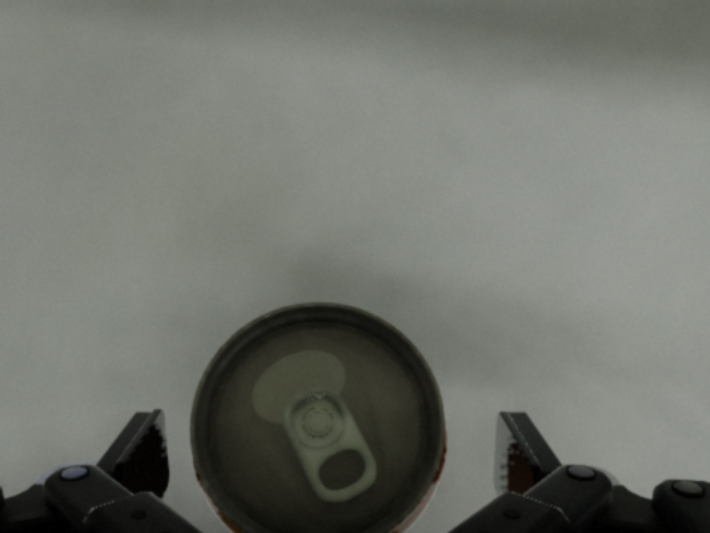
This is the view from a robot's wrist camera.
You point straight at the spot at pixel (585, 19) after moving 0.109 m right and 0.128 m up.
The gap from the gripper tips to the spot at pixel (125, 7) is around 0.224 m.
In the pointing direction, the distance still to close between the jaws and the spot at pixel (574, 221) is 0.096 m.
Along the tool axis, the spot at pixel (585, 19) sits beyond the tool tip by 0.150 m.
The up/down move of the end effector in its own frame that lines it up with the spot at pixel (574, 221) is 0.046 m up.
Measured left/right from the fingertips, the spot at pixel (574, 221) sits 0.094 m right.
